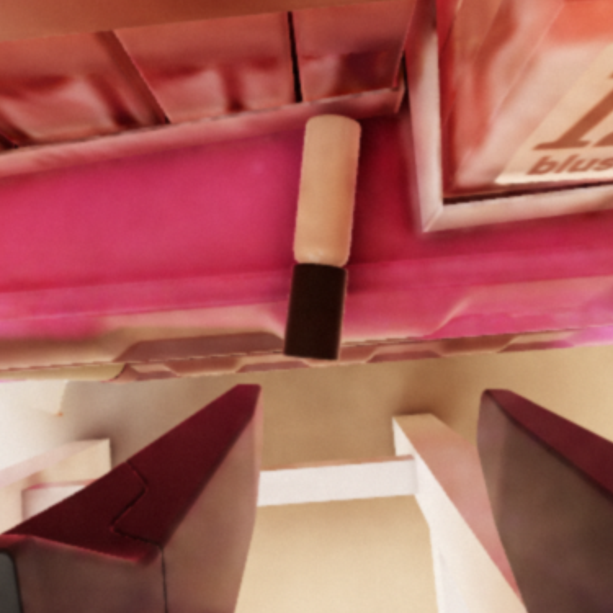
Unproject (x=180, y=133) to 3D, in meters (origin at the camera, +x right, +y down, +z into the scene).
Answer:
(-0.033, -0.046, 0.173)

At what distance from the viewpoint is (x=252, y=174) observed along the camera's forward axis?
18.3 cm

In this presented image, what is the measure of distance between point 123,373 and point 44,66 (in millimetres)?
371

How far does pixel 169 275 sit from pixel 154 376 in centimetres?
35.8

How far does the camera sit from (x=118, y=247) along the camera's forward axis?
0.596 ft

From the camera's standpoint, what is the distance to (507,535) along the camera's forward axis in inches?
3.71

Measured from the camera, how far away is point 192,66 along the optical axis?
0.14 meters

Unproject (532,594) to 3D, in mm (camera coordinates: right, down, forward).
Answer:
(29, 37, 87)

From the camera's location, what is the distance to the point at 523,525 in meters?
0.09

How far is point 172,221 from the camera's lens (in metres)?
0.18

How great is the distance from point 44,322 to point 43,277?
1.3 cm

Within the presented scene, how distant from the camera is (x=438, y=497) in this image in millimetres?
306

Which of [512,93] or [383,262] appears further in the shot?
[383,262]

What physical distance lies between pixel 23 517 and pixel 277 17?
1.235 ft

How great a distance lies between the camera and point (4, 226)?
0.600ft

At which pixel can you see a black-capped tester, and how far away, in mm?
(334, 146), 168 mm

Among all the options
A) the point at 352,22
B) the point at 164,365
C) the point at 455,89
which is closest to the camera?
the point at 352,22

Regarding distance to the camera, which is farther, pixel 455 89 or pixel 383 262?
pixel 383 262
